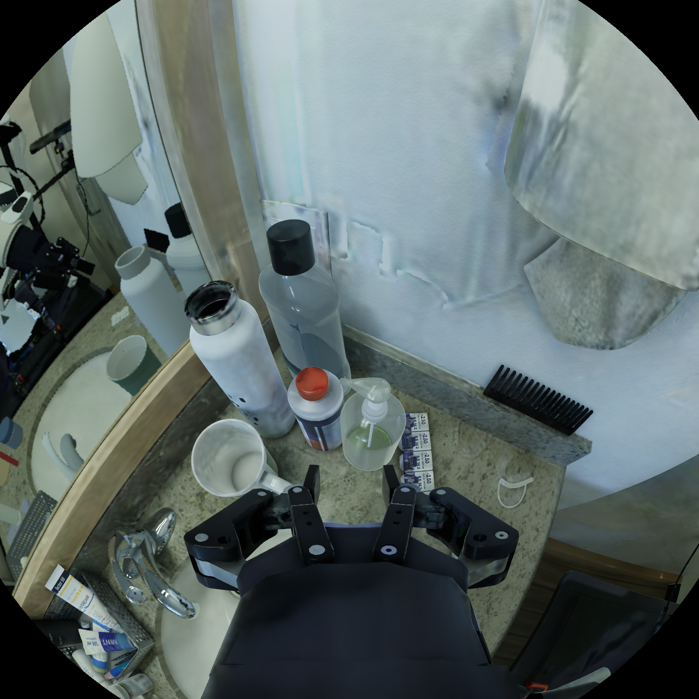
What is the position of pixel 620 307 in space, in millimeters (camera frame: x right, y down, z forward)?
(173, -27, 125)

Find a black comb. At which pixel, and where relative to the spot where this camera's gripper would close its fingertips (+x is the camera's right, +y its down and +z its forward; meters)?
(571,428), offset (0.301, 0.019, 0.114)

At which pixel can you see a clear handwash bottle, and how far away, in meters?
(366, 441), 0.282 meters

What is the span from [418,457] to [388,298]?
0.220 metres

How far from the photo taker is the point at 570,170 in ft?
0.265

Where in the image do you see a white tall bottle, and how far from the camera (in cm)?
[234,342], 23.5 cm

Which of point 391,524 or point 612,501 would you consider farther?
point 612,501

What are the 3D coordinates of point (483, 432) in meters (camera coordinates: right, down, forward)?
(0.210, 0.129, 0.405)

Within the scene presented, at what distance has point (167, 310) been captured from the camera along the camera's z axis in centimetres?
28.7

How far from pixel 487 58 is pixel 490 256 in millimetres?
175

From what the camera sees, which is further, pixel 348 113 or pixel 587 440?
pixel 587 440

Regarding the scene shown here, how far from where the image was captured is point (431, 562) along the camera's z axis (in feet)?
0.268

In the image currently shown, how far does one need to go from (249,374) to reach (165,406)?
0.155 metres

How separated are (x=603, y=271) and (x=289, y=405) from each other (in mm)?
377

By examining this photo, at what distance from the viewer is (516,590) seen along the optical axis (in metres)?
0.251

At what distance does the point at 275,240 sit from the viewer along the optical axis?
9.76 inches

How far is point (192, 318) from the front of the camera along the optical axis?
0.695ft

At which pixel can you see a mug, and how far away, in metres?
(240,449), 0.366 metres

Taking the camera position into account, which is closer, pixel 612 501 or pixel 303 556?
pixel 303 556

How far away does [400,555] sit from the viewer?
8.1cm

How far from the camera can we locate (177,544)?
0.298 meters
